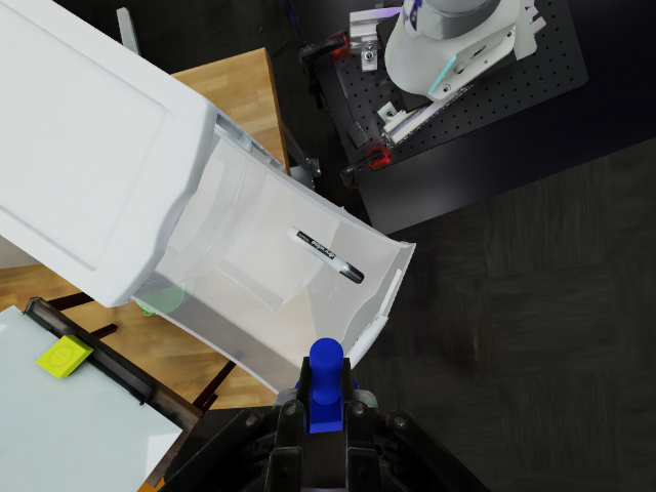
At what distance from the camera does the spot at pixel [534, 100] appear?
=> 17.2 inches
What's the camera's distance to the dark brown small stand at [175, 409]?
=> 15.4 inches
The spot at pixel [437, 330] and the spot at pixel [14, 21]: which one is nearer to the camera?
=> the spot at pixel [14, 21]
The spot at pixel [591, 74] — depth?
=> 16.9 inches
